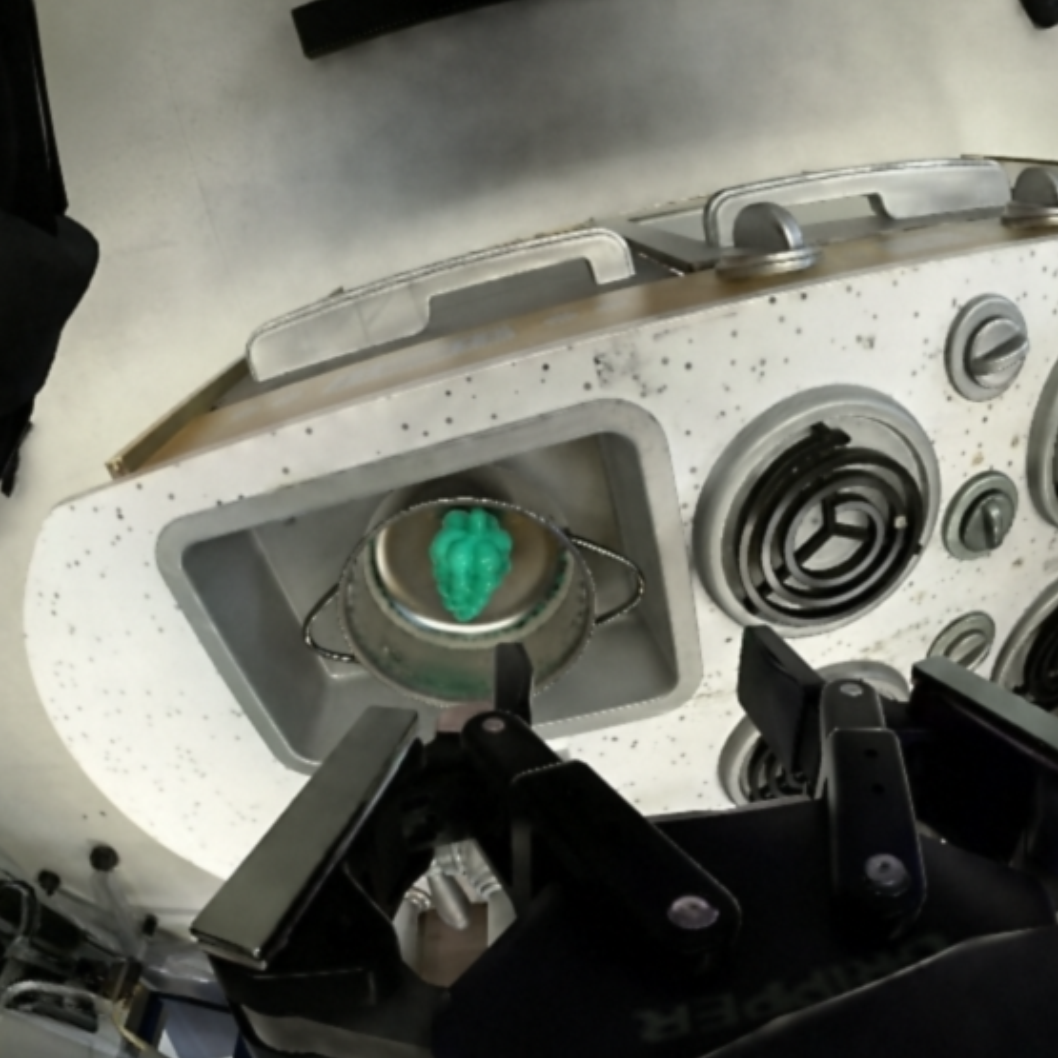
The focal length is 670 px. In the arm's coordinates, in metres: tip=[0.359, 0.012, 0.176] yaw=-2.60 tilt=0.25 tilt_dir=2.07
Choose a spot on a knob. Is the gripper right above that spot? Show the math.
Knob: pixel (757, 231)
Spot straight below the gripper: (559, 403)
Offset right in the picture: about 0.097 m
Offset up in the picture: about 0.092 m
Picture right, in the arm's axes = (cos(yaw), sin(yaw)) = (cos(-2.60), sin(-2.60)) = (-0.857, -0.516)
Picture up, in the arm's axes = (-sin(yaw), cos(yaw)) = (0.516, -0.857)
Move = offset right * picture right + offset up * picture up = 0.097 * (-0.857, -0.516) + 0.092 * (0.516, -0.857) = (-0.036, -0.129) m
Goal = tip + move = (0.359, 0.012) + (-0.036, -0.129) = (0.323, -0.117) m
Length of the move = sqrt((-0.036)^2 + (-0.129)^2) = 0.134 m
Lined up (within 0.02 m)? 0.134 >= 0.02, so no
